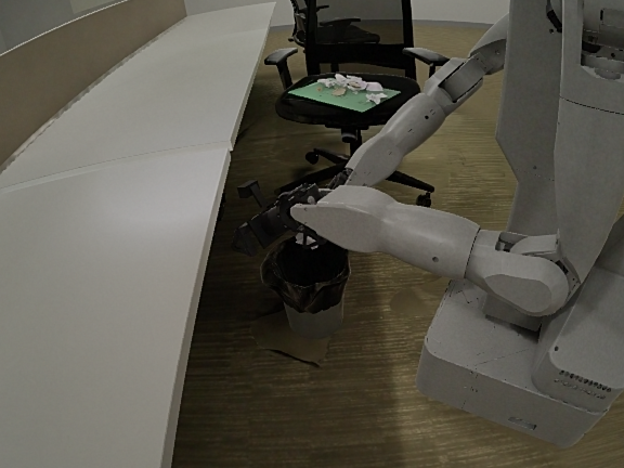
(1) Please report the distance between the lens and the green folder at (x=348, y=98). Round it.
Solution: Approximately 1.5 metres.
(2) Compared to point (x=296, y=190), how much farther from the lens is point (x=313, y=317)? Round it.
Solution: The gap is 0.4 metres.
(3) the depth at point (x=569, y=31)? Round it.
Solution: Close to 0.4 metres.
